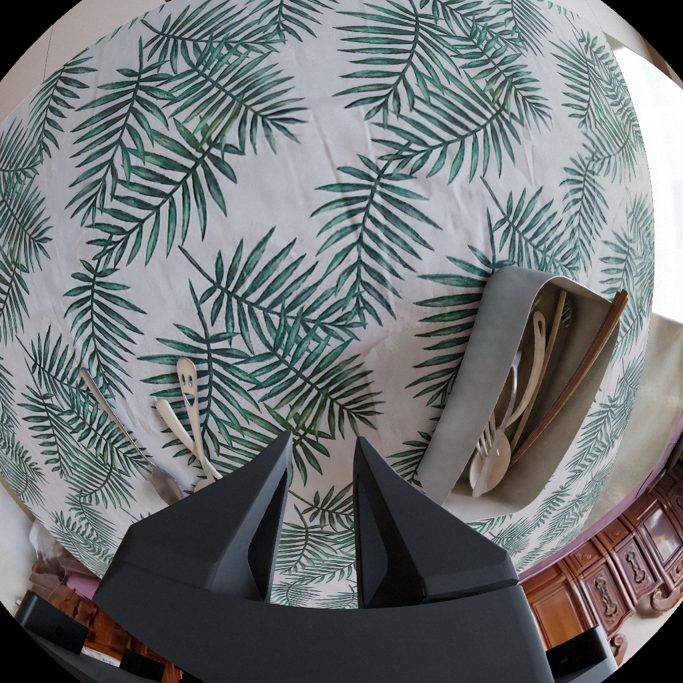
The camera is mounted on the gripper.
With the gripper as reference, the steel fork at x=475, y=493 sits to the right.
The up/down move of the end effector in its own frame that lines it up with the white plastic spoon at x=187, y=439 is 3 in down.
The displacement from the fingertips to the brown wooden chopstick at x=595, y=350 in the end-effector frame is 8 in to the right, 0 in up and 3 in forward.
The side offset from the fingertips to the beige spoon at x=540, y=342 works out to 7 in to the right.
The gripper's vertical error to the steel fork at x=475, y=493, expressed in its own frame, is 5 in down.
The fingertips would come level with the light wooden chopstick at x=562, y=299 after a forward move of 5 in.
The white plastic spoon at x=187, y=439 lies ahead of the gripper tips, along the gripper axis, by 3 in.
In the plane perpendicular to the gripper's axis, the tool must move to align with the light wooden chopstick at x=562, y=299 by 8 in to the right and 1 in up.
